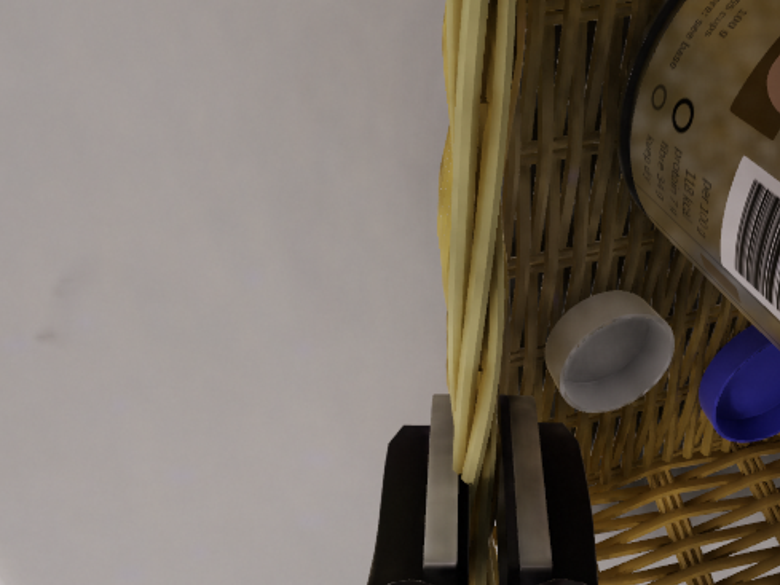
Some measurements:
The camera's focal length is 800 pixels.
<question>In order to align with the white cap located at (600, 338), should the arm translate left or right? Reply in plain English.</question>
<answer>To center on the white cap located at (600, 338), the arm must translate right.</answer>
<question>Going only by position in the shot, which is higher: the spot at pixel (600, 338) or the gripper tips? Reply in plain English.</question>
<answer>In the shot, the spot at pixel (600, 338) appears higher than the gripper tips.</answer>
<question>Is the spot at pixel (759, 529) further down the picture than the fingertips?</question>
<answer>Yes.</answer>
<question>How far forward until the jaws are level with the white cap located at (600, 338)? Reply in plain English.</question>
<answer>For the fingertips to be even with the white cap located at (600, 338), the arm must advance 0.051 metres.</answer>
